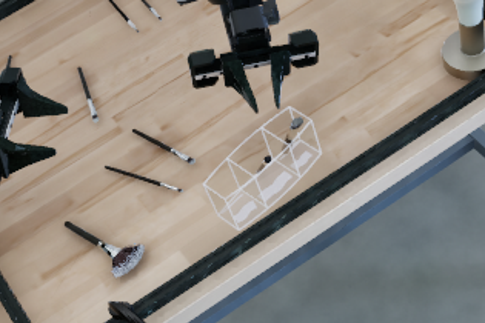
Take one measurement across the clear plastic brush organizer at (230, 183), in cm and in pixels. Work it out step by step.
Physical size: about 19.3 cm
Opposite edges: (217, 214), (311, 120)
Apparent size = sqrt((311 - 217)^2 + (214 - 120)^2) = 133 px
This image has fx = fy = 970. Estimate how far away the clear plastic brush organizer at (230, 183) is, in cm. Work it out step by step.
Distance from the camera = focal length * physical size / apparent size = 970 * 19.3 / 133 = 140.8 cm
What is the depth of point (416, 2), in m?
1.61
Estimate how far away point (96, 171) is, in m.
1.53
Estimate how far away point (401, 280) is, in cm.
222.2
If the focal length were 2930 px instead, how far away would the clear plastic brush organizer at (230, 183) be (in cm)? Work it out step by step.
Distance from the camera = focal length * physical size / apparent size = 2930 * 19.3 / 133 = 425.2 cm
